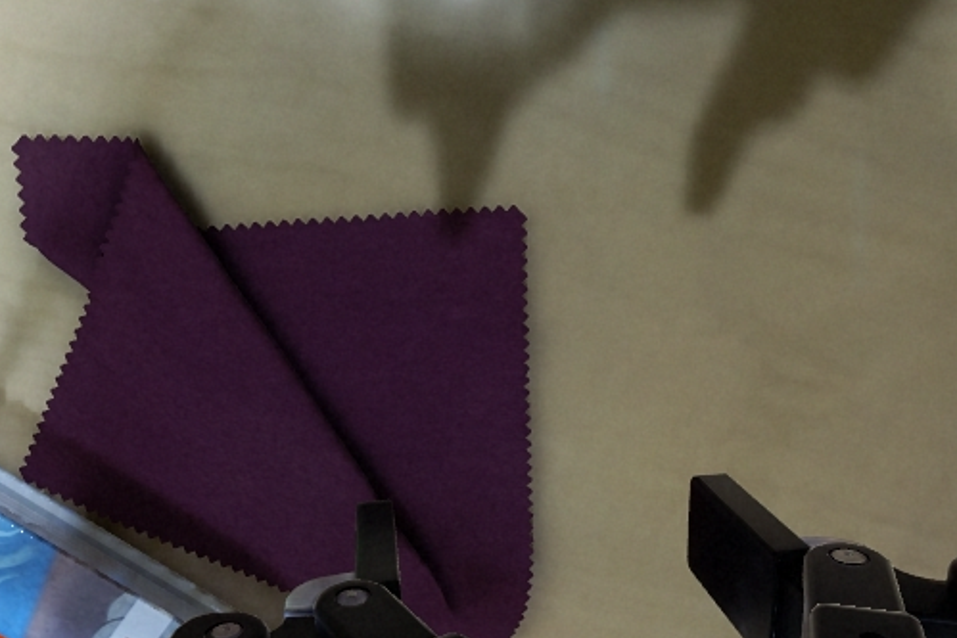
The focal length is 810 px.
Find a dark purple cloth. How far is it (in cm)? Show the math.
Pixel: (403, 349)
Opposite edges: (235, 572), (298, 218)
Span in pixels = √((298 − 235)² + (572 − 218)²) = 360 px
True span ≈ 11.4 cm
Distance = focal length × true span ÷ span in pixels = 810 × 11.4 ÷ 360 = 25.6 cm
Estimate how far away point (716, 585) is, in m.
0.15
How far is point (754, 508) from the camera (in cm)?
14.6
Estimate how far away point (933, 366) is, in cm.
25.3
